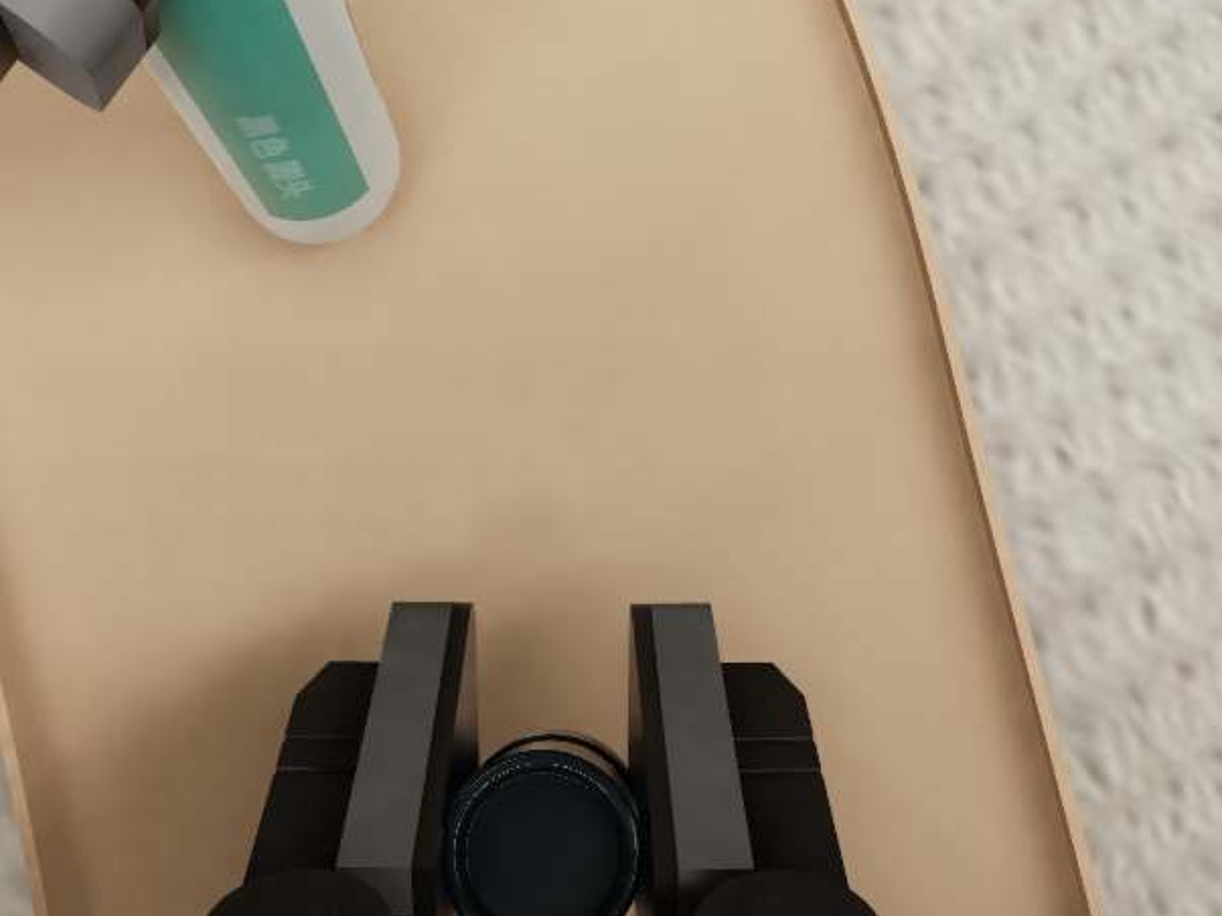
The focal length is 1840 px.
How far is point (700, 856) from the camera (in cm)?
12.3
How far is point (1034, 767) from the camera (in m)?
0.176
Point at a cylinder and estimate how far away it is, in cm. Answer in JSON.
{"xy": [552, 813], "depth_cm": 12.9}
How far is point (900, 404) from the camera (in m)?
0.184
